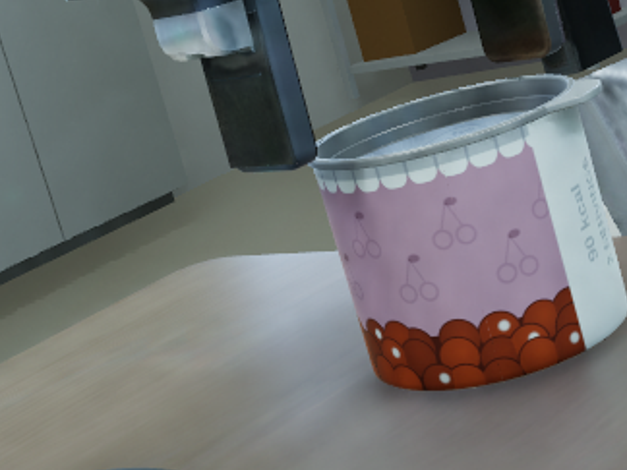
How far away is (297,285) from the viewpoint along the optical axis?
46.1 centimetres

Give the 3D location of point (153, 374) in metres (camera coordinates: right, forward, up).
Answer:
(-0.044, 0.415, -0.038)

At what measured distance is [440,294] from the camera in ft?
1.075

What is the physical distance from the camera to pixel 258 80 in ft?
1.007

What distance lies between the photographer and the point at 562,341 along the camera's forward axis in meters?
0.330

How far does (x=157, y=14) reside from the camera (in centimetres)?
30.3

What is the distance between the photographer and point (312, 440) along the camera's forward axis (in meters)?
0.332

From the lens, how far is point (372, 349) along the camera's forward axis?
1.151 ft

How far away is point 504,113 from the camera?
37.3cm

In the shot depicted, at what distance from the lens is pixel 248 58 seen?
30.7 centimetres

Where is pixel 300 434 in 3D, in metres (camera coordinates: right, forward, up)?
(-0.003, 0.337, -0.045)

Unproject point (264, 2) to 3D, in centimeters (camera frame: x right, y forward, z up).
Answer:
(-1.0, 30.2, 4.8)
